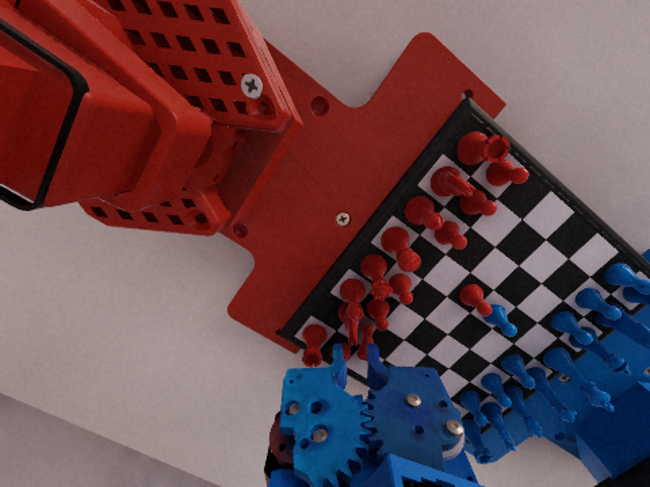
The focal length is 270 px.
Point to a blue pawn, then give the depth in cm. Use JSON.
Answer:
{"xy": [500, 311], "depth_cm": 17.4}

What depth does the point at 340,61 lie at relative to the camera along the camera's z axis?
15.2 centimetres

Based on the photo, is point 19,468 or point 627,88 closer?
point 627,88

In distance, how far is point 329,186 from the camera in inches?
6.52

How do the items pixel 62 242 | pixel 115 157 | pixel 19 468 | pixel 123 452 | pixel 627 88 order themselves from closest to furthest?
1. pixel 115 157
2. pixel 627 88
3. pixel 62 242
4. pixel 19 468
5. pixel 123 452

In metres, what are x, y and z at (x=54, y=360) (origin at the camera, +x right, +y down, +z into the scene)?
(-0.217, 0.095, 0.232)

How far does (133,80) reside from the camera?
6.8 centimetres

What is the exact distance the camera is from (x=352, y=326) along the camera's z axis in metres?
0.160

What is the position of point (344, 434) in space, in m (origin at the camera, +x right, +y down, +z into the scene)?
(0.007, 0.059, 0.084)

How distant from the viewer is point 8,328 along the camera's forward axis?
0.222 m

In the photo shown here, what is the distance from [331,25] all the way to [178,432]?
0.337m

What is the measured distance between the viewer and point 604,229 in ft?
0.527

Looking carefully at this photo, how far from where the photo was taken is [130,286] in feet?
0.675

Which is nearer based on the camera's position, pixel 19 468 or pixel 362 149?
pixel 362 149

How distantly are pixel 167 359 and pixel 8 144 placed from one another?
21.7cm

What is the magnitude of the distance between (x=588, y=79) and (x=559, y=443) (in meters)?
0.284

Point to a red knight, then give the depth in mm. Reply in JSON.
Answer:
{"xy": [444, 179], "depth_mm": 140}

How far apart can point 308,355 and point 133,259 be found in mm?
139

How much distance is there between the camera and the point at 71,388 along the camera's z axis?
0.793ft
